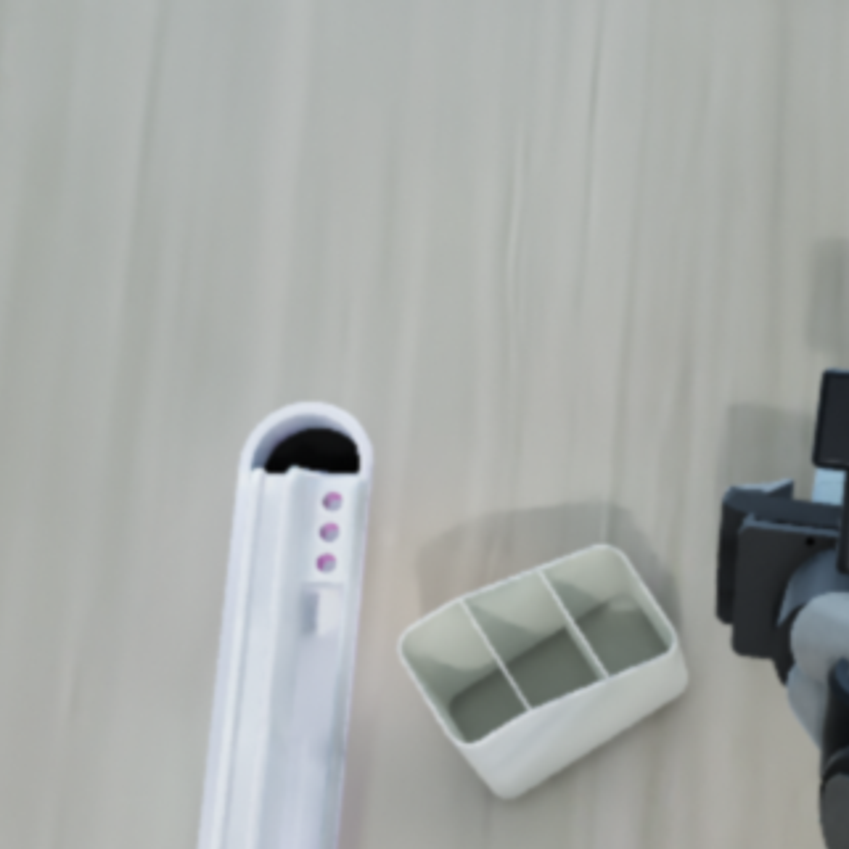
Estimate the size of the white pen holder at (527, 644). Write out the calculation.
Real span ≈ 11.8 cm
Edge pixels: (441, 725), (650, 594)
Span in pixels = √((650 - 441)² + (725 - 594)²) = 247 px
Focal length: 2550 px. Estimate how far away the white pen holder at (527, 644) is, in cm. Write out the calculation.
Distance = focal length × real span / span in pixels = 2550 × 11.8 / 247 = 121.8 cm
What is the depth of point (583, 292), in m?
1.31
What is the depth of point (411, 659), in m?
1.17
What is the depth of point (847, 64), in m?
1.32
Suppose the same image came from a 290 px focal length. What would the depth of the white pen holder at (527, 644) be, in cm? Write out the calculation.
Distance = focal length × real span / span in pixels = 290 × 11.8 / 247 = 13.9 cm
